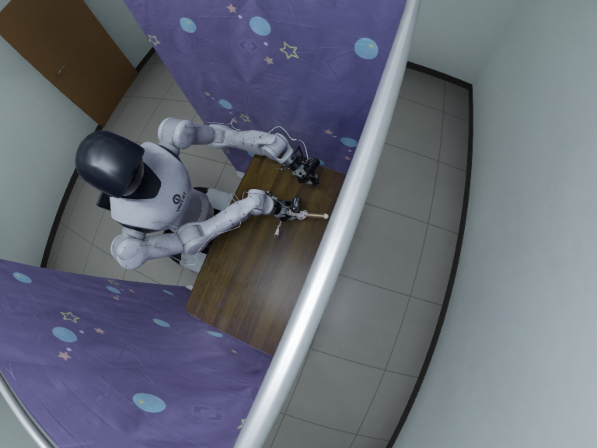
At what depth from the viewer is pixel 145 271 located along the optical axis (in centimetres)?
213.3

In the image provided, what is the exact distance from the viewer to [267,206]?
1.185m

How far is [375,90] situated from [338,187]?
0.687 m

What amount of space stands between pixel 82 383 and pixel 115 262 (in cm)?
226.1

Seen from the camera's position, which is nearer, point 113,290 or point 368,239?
point 113,290

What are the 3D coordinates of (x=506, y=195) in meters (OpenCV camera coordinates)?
(1.303, -0.178, 1.339)

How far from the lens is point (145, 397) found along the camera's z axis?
44.1cm

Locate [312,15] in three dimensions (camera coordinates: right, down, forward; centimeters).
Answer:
(3.5, -53.4, 55.1)

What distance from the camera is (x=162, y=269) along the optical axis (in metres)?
2.122

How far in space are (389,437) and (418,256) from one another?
151.3 centimetres

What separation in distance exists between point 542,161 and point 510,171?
0.353 meters

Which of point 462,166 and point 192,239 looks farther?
point 462,166

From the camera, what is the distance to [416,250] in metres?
1.971

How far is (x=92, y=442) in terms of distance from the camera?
0.231m

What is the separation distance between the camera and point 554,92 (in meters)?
0.865

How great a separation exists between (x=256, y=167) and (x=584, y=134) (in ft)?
5.523

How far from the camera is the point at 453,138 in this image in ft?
7.151

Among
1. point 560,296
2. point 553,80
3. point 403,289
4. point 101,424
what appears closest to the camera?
point 101,424

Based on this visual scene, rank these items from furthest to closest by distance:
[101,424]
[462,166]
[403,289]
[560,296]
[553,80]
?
[462,166]
[403,289]
[553,80]
[560,296]
[101,424]

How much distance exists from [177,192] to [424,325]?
1902 millimetres

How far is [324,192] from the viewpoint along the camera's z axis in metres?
1.374

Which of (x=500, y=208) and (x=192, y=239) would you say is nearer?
(x=192, y=239)

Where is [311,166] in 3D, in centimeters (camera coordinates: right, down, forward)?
(5.1, -22.9, 105.2)
